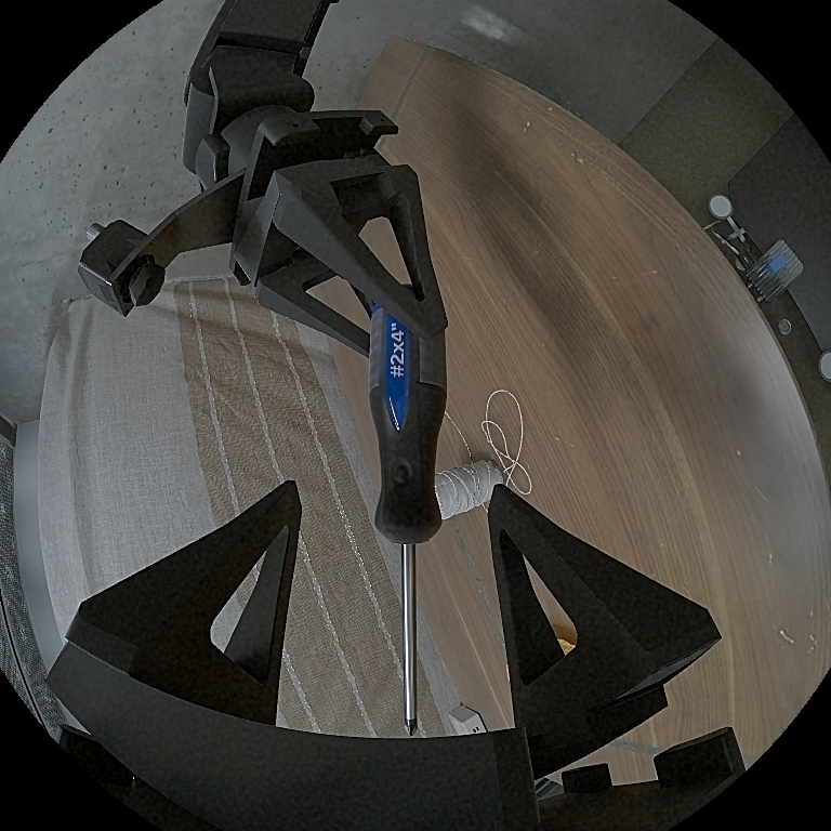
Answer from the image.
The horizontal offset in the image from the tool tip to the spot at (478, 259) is 9.2 cm right.
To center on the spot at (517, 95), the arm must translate right.
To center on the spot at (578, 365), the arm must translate right.
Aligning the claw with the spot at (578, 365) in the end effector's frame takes 16.2 cm right and 2.5 cm down.
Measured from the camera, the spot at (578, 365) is 27.8 cm away.
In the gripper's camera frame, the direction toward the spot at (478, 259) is up.
